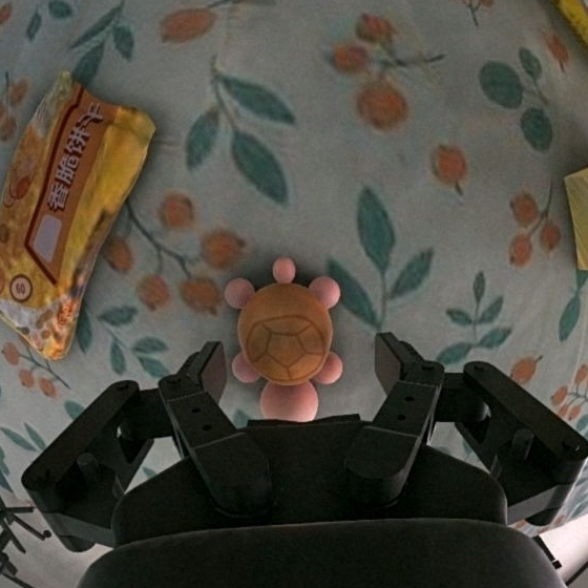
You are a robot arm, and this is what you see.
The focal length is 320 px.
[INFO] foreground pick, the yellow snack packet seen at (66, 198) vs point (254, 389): the yellow snack packet seen at (66, 198)
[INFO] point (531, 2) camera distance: 11.8 cm
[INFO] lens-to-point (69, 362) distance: 17.7 cm
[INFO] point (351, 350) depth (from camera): 17.6 cm
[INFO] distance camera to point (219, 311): 17.0 cm
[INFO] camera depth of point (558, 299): 17.3 cm
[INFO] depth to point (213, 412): 7.8 cm
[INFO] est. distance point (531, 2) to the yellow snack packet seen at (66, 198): 33.6 cm
